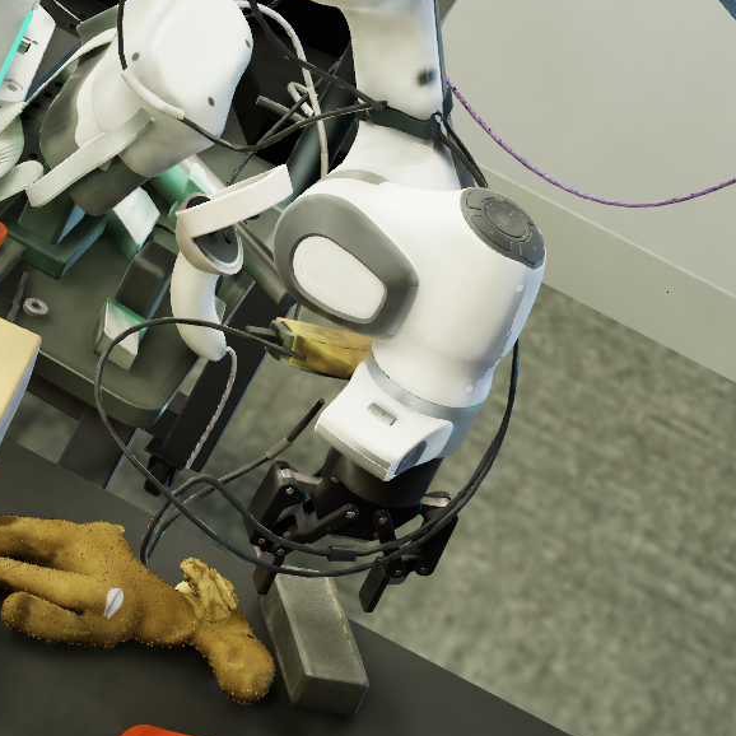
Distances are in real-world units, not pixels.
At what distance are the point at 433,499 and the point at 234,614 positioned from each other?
0.539 ft

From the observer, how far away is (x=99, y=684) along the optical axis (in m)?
3.103

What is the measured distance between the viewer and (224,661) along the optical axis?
312.3 cm

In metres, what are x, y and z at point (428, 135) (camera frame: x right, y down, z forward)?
(0.042, -0.161, 3.115)

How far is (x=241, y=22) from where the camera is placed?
11.078 ft

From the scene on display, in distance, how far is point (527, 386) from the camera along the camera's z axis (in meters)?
5.147

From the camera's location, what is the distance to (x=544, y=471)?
501.1cm

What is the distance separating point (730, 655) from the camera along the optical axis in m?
4.859

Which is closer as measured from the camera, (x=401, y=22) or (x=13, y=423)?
(x=401, y=22)

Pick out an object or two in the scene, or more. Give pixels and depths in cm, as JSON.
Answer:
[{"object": "dark grey whiteboard eraser", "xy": [311, 666], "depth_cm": 316.5}, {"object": "brown moose", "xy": [206, 616], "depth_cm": 314.3}, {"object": "vr controller", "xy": [201, 251], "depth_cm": 331.2}, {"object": "vr headset", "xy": [105, 119], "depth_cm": 326.7}]

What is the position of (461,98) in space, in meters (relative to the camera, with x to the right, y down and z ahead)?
(0.073, -0.211, 3.509)

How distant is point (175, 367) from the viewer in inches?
132.80

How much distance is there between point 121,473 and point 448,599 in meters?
0.372

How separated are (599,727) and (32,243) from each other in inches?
56.36

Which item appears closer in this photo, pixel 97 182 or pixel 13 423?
pixel 97 182

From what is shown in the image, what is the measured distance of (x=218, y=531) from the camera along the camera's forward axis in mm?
4656

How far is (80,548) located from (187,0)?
1.413 feet

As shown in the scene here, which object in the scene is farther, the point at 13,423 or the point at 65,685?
the point at 13,423
